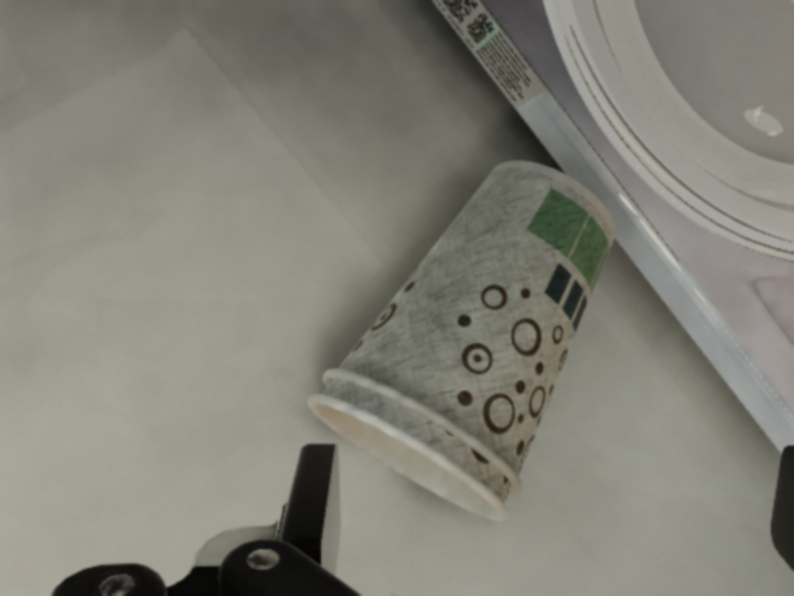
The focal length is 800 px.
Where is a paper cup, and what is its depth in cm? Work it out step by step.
Location: (405, 435)
Opposite edges: (324, 392), (505, 501)
Apparent size = sqrt((505 - 324)^2 + (501 - 392)^2) = 211 px
Actual size: about 7.6 cm
Depth = focal length * actual size / apparent size = 800 * 7.6 / 211 = 28.8 cm
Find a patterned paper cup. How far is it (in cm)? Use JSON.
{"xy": [483, 301], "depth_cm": 29.0}
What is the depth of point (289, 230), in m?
0.340
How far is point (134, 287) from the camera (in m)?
0.321
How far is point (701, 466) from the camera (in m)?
0.396
